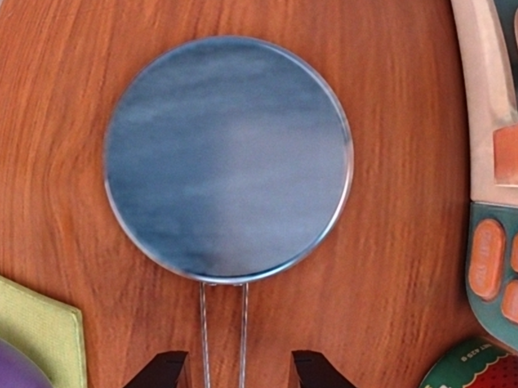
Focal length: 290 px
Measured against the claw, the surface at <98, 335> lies left.
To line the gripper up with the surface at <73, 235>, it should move 8cm to the left and 5cm up.
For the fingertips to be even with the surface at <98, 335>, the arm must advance 2cm.
